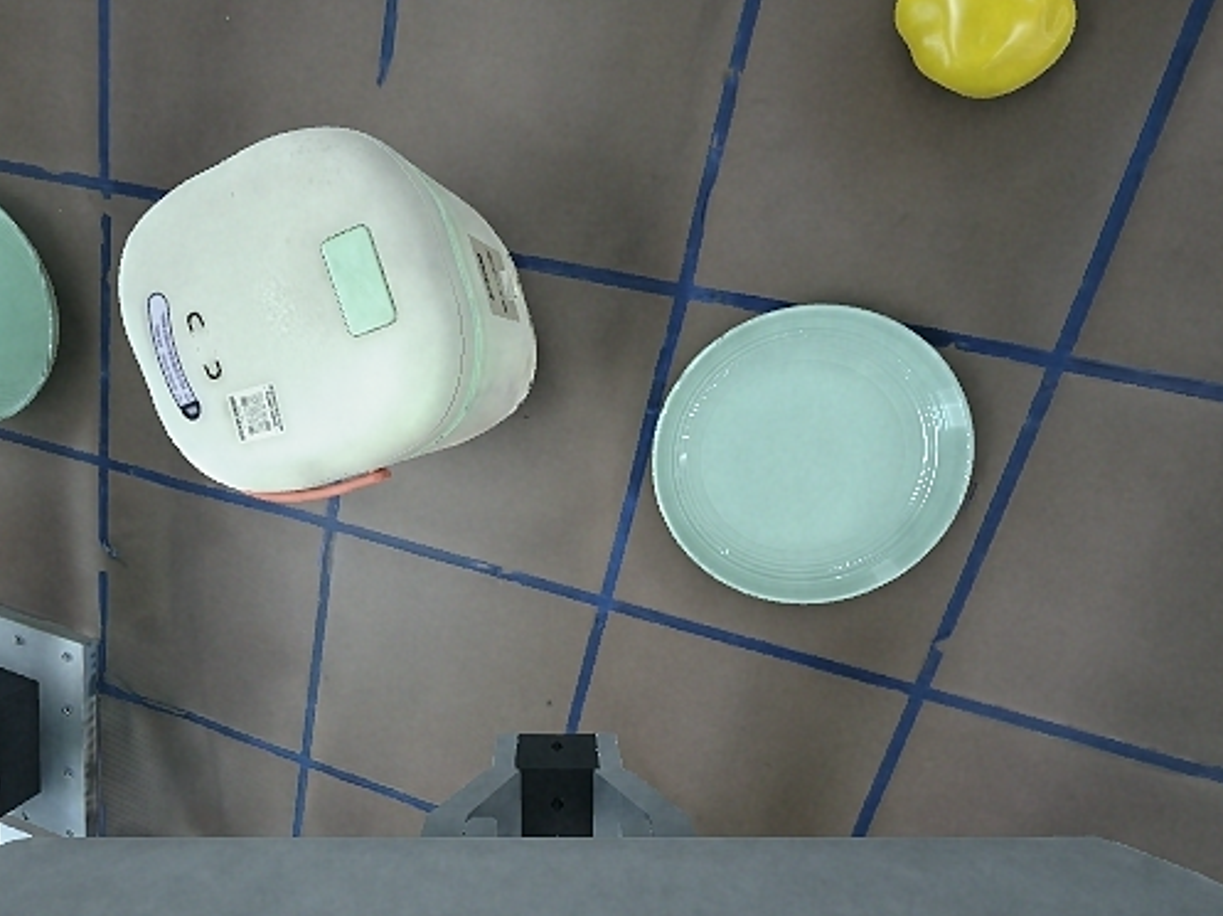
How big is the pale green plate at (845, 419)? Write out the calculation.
True span ≈ 19.9 cm
Edges: (813, 305), (813, 603)
Apparent span = 603 − 305 = 298 px
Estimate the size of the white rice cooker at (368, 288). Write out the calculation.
True span ≈ 20.5 cm
Edges: (152, 393), (491, 229)
Apparent span = √((491 − 152)² + (393 − 229)²) = 377 px
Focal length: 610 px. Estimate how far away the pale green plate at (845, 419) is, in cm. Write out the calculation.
Distance from the camera = focal length × true span ÷ apparent span = 610 × 19.9 ÷ 298 = 40.7 cm
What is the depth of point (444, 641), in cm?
53.3
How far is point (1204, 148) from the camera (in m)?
0.347
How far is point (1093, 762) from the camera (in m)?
0.432
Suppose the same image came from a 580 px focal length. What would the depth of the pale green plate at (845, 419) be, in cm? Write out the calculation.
Distance from the camera = focal length × true span ÷ apparent span = 580 × 19.9 ÷ 298 = 38.7 cm
